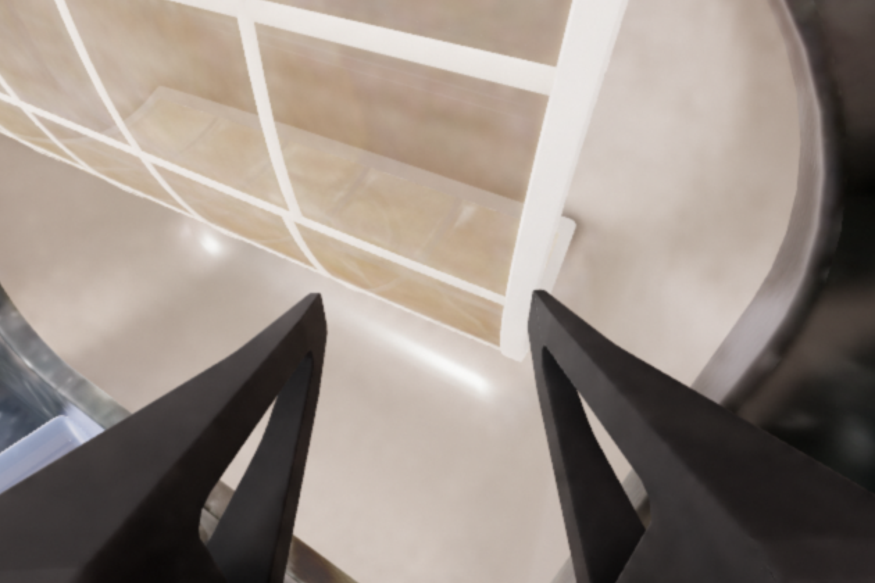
### Please report the distance between the fingertips and the spot at pixel (688,2). Use cm. Leave out the unit.
11.7

### Are the gripper fingertips closer than 20 cm to the spot at pixel (154,390)? (Y/N)
N

### Approach-axis distance from fingertips to the spot at pixel (688,221), please. Use cm. Leave out the unit.
5.9

### Is the spot at pixel (688,221) positioned to the left or right of the gripper in this frame?
right

